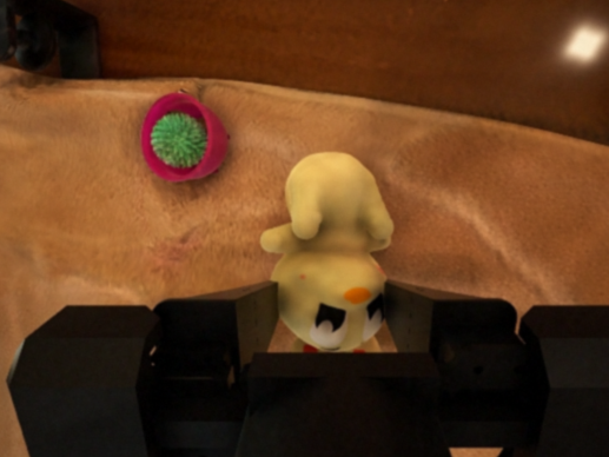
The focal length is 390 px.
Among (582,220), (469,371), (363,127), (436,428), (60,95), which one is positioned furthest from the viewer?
(60,95)

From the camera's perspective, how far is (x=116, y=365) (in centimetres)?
10.8

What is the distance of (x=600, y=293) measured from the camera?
213mm

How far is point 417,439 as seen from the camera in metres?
0.083

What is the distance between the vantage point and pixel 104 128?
0.312 meters

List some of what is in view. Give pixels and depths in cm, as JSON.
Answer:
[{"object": "bunny toy", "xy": [311, 303], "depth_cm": 17.8}, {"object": "pink cup", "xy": [156, 112], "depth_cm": 28.3}, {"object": "green spiky ball", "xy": [187, 151], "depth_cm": 27.6}]

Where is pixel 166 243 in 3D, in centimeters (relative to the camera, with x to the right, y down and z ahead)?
(-11.1, 1.2, 32.4)

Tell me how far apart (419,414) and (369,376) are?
0.015 metres

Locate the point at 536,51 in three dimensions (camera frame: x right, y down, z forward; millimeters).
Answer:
(133, -102, 218)

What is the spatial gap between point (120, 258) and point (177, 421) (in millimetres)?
262

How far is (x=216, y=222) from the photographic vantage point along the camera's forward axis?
0.303m

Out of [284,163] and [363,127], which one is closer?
[363,127]

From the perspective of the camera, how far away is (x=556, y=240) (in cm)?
21.8

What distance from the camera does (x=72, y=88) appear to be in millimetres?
319

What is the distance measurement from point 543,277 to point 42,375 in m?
0.240

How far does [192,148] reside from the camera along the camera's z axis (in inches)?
11.04

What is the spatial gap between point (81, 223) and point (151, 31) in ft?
0.567

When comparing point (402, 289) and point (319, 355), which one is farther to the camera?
point (402, 289)
